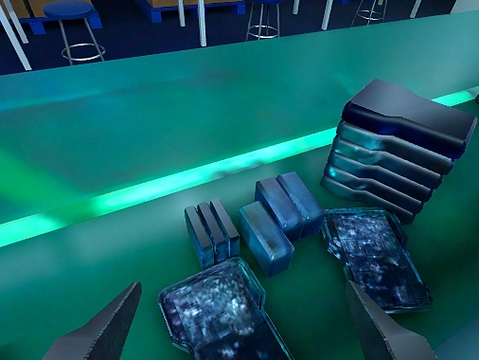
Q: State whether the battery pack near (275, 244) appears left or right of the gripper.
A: Right
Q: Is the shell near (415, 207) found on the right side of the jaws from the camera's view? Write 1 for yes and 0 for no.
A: 1
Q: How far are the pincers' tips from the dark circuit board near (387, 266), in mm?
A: About 280 millimeters
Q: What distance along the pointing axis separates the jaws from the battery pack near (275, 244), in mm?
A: About 171 millimeters
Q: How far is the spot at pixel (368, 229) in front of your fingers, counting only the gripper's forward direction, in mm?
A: About 229 millimeters
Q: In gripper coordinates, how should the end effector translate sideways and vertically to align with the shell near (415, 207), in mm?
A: Right by 224 millimeters, down by 96 millimeters
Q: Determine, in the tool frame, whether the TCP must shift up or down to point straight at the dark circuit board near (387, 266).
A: Down
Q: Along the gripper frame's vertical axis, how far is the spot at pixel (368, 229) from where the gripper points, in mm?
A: Down by 119 millimeters
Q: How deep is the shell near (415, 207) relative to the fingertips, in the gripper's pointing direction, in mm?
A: About 250 millimeters
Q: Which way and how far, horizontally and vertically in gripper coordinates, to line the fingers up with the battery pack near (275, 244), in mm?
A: Right by 30 millimeters, down by 103 millimeters
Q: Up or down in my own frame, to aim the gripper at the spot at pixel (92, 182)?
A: Down
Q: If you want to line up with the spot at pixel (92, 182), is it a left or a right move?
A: Left
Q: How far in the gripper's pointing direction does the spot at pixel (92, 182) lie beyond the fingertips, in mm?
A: About 311 millimeters
